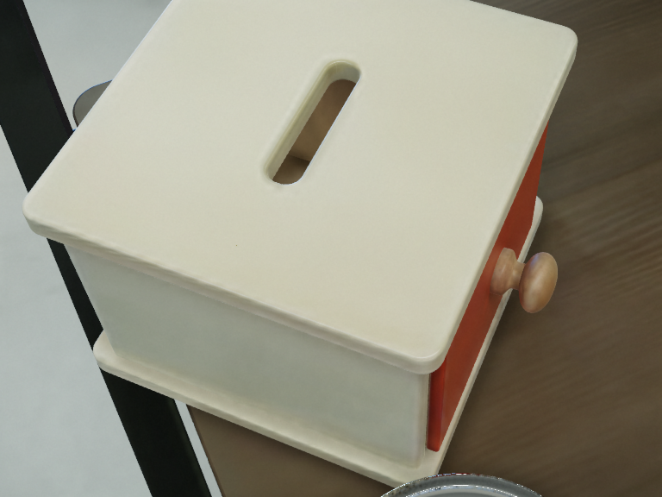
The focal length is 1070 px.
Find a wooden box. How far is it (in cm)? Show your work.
Location: (215, 200)
Edges: (96, 102), (554, 287)
Span in the image = √((554 − 96)² + (287 − 102)²) = 494 px
True span ≈ 17.5 cm
Depth = focal length × true span ÷ span in the image = 1070 × 17.5 ÷ 494 = 37.9 cm
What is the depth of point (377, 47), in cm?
38.7
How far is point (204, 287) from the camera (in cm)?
33.7
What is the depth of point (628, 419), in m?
0.419
